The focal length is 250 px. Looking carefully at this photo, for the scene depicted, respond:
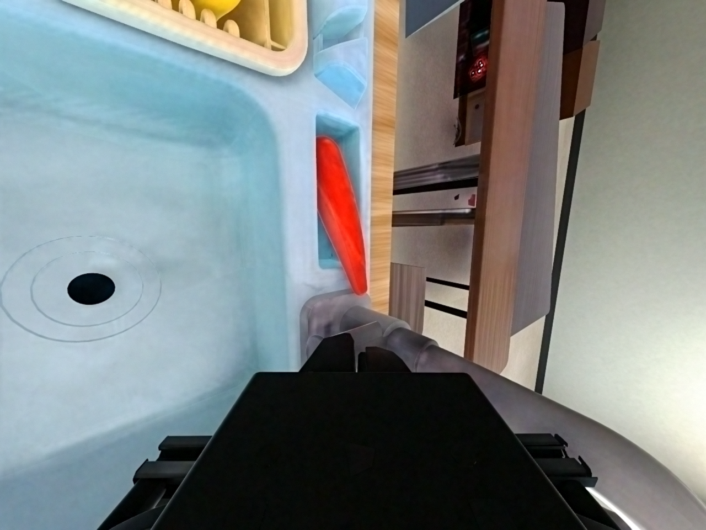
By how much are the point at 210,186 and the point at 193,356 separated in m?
0.118

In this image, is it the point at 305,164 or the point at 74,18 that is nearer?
the point at 74,18

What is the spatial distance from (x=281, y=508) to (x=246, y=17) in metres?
0.175

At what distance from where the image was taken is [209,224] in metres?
0.167

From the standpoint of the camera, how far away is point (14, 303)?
4.72 inches

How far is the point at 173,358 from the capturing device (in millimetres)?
165

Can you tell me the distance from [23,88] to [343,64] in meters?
0.142

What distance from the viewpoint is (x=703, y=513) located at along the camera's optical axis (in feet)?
0.211

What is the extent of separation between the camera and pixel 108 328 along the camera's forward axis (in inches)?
5.62

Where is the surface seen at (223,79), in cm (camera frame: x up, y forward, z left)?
(8.5, 11.4, 6.0)

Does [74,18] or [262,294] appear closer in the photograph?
[74,18]

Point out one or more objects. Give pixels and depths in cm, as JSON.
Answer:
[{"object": "orange red carrot", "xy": [351, 247], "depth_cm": 15.7}]

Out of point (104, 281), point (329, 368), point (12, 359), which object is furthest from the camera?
point (104, 281)

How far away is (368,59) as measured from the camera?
0.522 ft

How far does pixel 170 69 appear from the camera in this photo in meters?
0.105

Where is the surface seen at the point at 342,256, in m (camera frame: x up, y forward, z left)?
(0.005, 0.159, 0.007)

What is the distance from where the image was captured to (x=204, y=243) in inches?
6.57

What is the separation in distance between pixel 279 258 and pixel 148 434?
0.134 m
